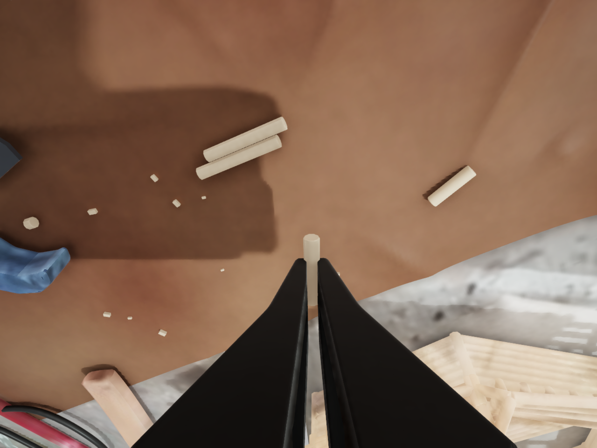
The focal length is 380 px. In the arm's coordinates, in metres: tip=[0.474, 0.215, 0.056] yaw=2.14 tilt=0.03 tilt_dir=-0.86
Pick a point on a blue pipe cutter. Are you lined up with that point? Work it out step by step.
Blue pipe cutter: at (15, 271)
Where the gripper would land: (312, 209)
Gap right in the picture ≈ -0.119 m
Gap up in the picture ≈ -0.017 m
Picture right, in the arm's axes = (cos(yaw), sin(yaw)) = (cos(2.14), sin(2.14)) = (-0.539, 0.842)
Picture up, in the arm's axes = (-sin(yaw), cos(yaw)) = (-0.842, -0.539)
Move = gap right · picture right + gap up · picture up = -0.119 · (-0.539, 0.842) + (-0.017) · (-0.842, -0.539) = (0.078, -0.091) m
Target = tip + move = (0.474, 0.215) + (0.078, -0.091) = (0.552, 0.124) m
Distance to move = √(0.078² + (-0.091)²) = 0.120 m
Lined up (within 0.02 m)? 0.120 ≥ 0.02, so no
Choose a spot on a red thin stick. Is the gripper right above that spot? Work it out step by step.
Red thin stick: at (29, 423)
Where the gripper would land: (312, 209)
Gap right in the picture ≈ -0.188 m
Gap up in the picture ≈ -0.162 m
Picture right, in the arm's axes = (cos(yaw), sin(yaw)) = (cos(2.14), sin(2.14)) = (-0.539, 0.842)
Picture up, in the arm's axes = (-sin(yaw), cos(yaw)) = (-0.842, -0.539)
Move = gap right · picture right + gap up · picture up = -0.188 · (-0.539, 0.842) + (-0.162) · (-0.842, -0.539) = (0.238, -0.071) m
Target = tip + move = (0.474, 0.215) + (0.238, -0.071) = (0.712, 0.144) m
Distance to move = √(0.238² + (-0.071)²) = 0.248 m
Lined up (within 0.02 m)? 0.248 ≥ 0.02, so no
